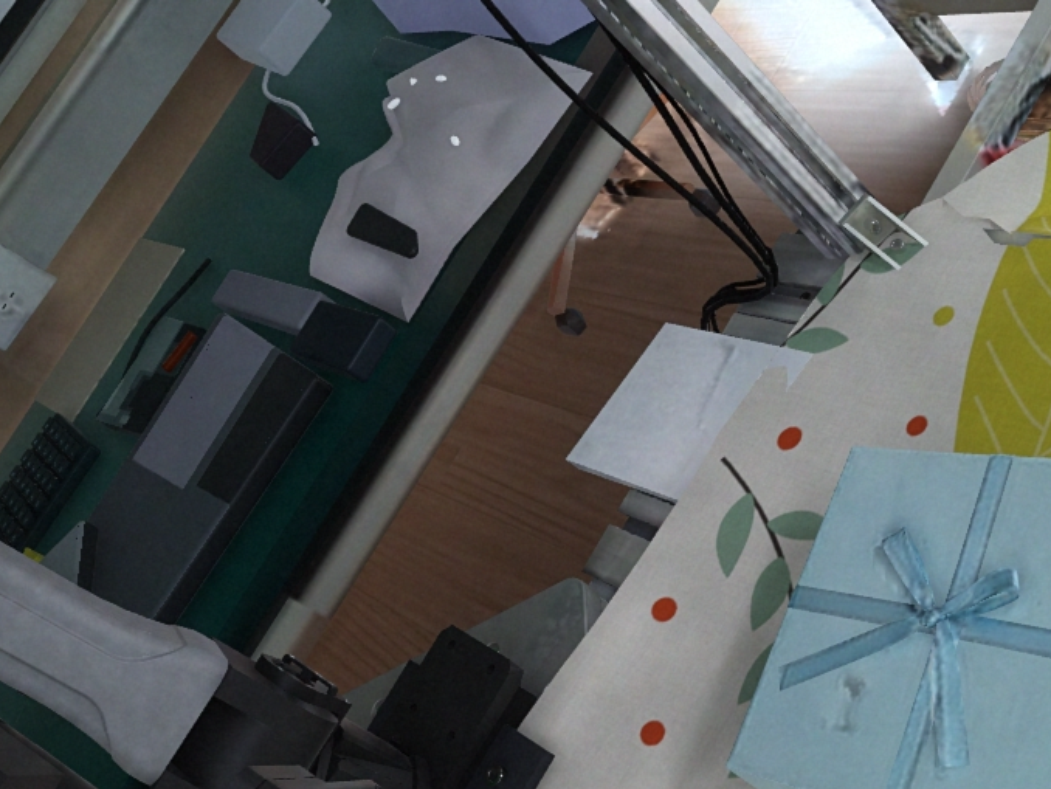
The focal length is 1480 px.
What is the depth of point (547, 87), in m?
1.096
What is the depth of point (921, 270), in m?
0.767
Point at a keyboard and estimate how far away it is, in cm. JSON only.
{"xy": [30, 521], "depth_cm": 135.7}
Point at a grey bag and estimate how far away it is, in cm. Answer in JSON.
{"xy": [462, 117], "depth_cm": 112.9}
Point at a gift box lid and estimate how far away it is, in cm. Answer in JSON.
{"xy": [980, 695], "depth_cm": 53.7}
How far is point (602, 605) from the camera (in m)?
0.812
